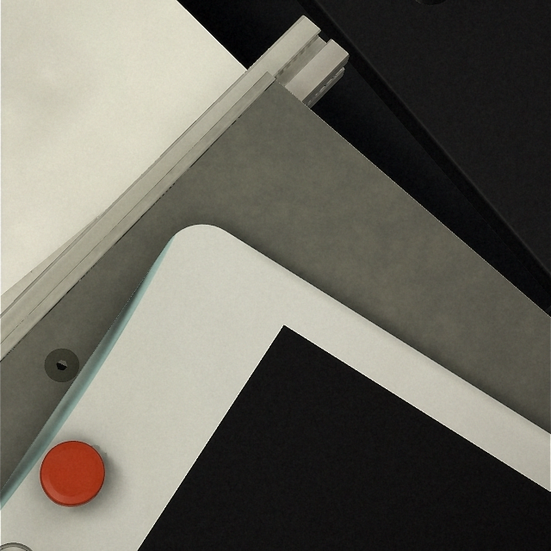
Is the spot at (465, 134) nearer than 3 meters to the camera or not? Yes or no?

yes

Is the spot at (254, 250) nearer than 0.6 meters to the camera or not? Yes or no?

no

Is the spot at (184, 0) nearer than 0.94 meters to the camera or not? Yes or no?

no

